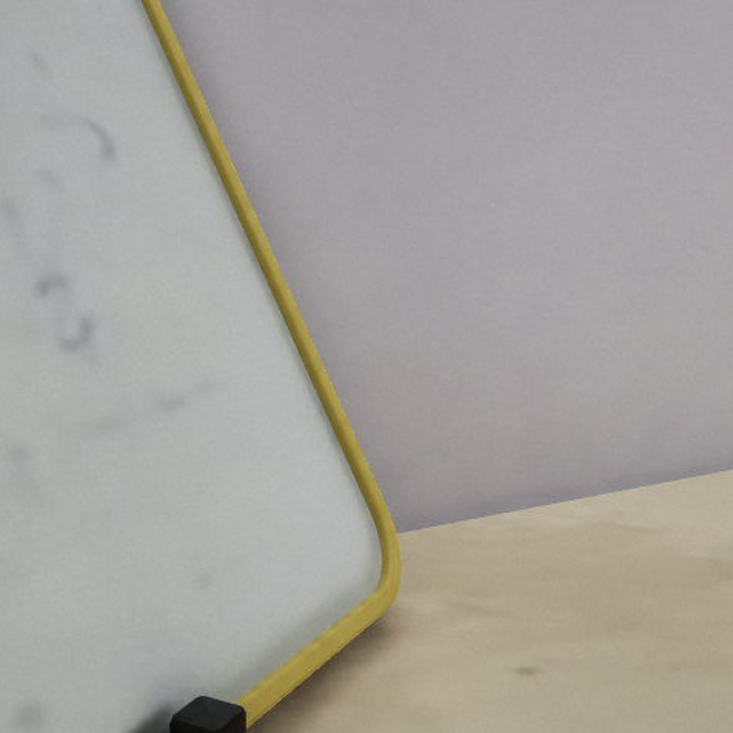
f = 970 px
**Can you tell how far pixel column 63, row 652 is from the camera?
a: 63.6 cm
b: 32.4 cm
c: 16.5 cm
d: 8.4 cm**
c

**Report the depth value at pixel column 404, row 536.
a: 34.6 cm
b: 220.9 cm
c: 119.0 cm
d: 64.1 cm**
a

**How far is pixel column 365, row 532 from me, looking through this camera?
a: 18.3 cm
b: 26.4 cm**
b

**please estimate depth for pixel column 256, row 532
a: 14.4 cm
b: 22.4 cm
c: 34.7 cm
d: 9.3 cm**
b

**How far is pixel column 310, row 510 from me, looking through this camera?
a: 24.6 cm
b: 45.7 cm**
a

**depth of pixel column 65, row 123
a: 5.8 cm
b: 22.7 cm
c: 44.7 cm
d: 11.5 cm**
b

**How far does pixel column 498, row 593 lie from the point of view of this shot?
a: 63.8 cm
b: 29.5 cm
c: 13.7 cm**
b

